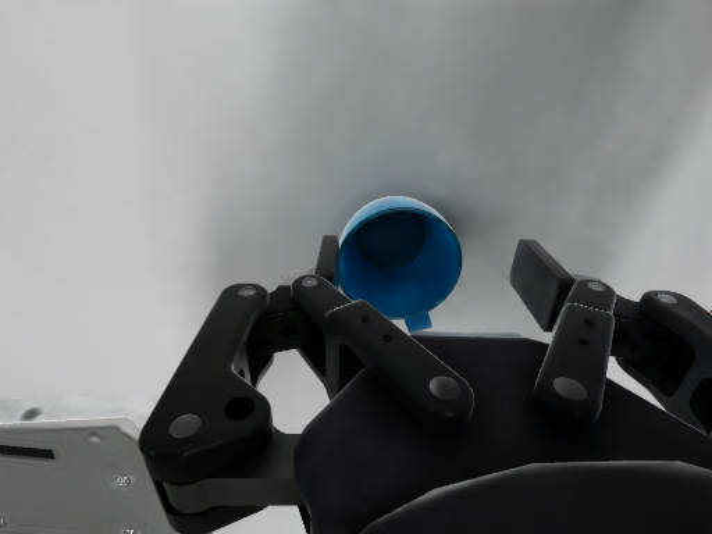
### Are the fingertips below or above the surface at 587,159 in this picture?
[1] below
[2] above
1

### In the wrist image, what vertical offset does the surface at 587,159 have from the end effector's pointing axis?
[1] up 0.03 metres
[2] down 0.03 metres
1

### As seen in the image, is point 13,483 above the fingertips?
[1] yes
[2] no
2

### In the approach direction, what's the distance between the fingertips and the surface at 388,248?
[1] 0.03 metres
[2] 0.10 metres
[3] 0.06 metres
1

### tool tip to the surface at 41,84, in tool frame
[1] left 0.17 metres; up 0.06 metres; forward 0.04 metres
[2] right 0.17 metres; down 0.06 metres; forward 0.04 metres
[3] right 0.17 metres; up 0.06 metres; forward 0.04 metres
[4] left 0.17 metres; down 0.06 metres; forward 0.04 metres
1

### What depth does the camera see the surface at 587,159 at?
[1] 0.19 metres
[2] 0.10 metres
1

